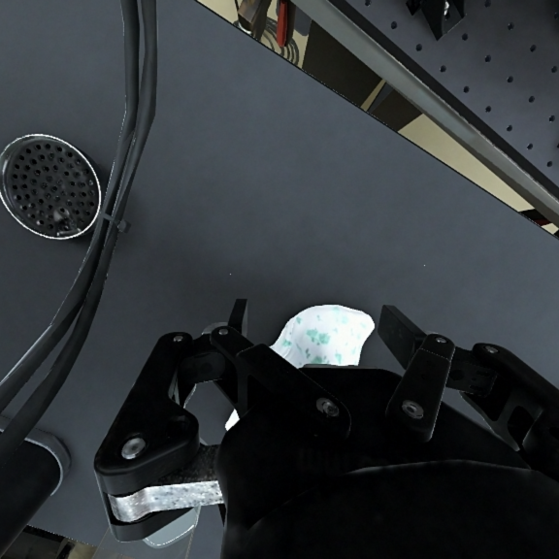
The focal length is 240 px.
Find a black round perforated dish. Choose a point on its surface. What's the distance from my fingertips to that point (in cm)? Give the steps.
Where the fingertips would meet: at (312, 307), depth ≈ 17.0 cm
Black round perforated dish: at (60, 195), depth ≈ 22.2 cm
Ahead = object depth - fingertip depth = 22.2 - 17.0 = 5.2 cm
Right of the fingertips ≈ -22.1 cm
Down from the fingertips ≈ -9.5 cm
Distance = √(ahead² + right² + down²) = √(5.2² + (-22.1)² + (-9.5)²) = 24.6 cm
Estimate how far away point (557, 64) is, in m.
0.23
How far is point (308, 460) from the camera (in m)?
0.06
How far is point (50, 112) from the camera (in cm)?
23.5
